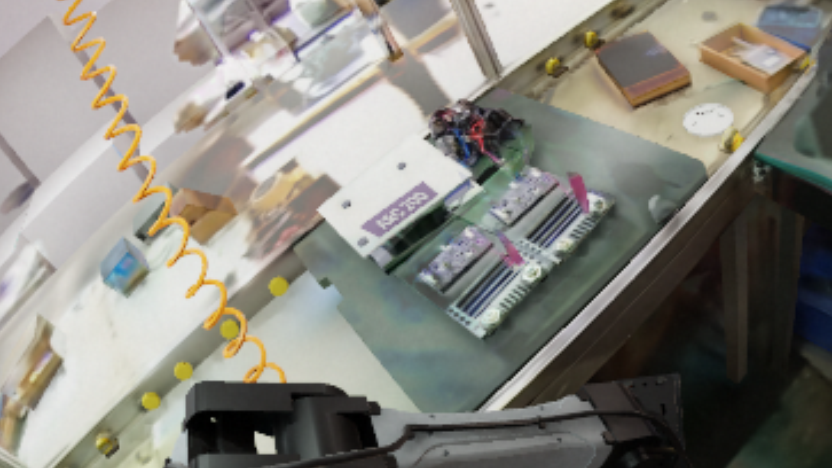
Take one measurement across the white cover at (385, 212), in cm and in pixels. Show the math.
Actual size ≈ 23.9 cm
Endpoints: (350, 245), (446, 156)
Size in the image = √((446 - 350)² + (245 - 156)²) = 131 px
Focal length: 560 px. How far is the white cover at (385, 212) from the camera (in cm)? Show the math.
Distance = focal length × actual size / size in the image = 560 × 23.9 / 131 = 102.2 cm
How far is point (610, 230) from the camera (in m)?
0.823
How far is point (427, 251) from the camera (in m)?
0.914
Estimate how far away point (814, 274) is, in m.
1.151
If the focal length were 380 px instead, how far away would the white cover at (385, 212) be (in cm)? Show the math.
Distance = focal length × actual size / size in the image = 380 × 23.9 / 131 = 69.3 cm
